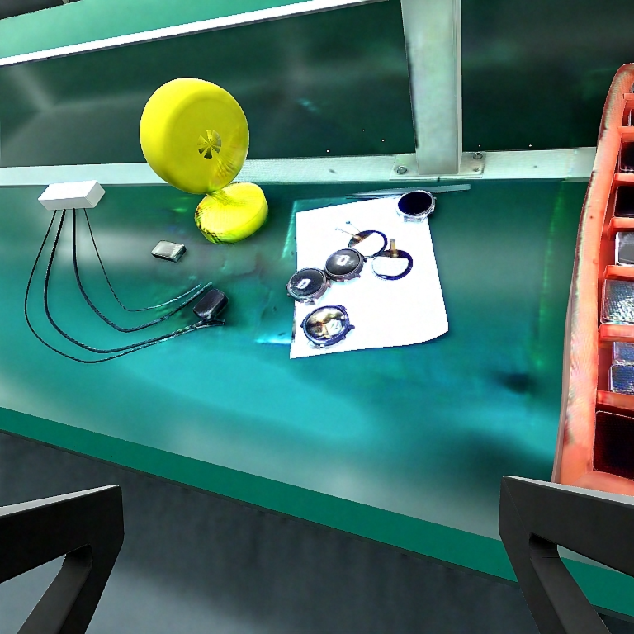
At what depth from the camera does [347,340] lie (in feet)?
1.407

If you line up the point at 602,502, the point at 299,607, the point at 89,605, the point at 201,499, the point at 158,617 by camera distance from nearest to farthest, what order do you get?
the point at 602,502, the point at 89,605, the point at 299,607, the point at 158,617, the point at 201,499

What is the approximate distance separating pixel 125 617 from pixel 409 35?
1310 millimetres

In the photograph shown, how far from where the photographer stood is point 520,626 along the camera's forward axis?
0.879m

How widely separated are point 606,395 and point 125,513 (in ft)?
4.199

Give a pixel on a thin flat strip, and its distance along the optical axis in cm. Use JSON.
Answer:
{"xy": [389, 193], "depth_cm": 53.2}

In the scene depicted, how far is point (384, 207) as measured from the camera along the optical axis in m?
0.524

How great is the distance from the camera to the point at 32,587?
118.4cm

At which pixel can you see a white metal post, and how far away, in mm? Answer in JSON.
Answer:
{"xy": [435, 37], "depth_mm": 411}

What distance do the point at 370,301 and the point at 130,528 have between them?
111.1 cm

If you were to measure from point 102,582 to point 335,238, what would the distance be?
449 millimetres

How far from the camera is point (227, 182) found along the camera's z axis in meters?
0.525

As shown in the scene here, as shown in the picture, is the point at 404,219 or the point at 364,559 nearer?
the point at 404,219

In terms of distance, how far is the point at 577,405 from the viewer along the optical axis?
30.8cm

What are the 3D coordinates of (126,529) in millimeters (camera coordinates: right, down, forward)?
(-515, 576, 1209)

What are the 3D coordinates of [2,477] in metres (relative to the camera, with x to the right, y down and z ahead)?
(-0.998, 0.510, 1.418)

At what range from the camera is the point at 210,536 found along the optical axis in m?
1.139

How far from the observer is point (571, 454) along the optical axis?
0.292 m

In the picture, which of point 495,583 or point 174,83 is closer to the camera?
point 174,83
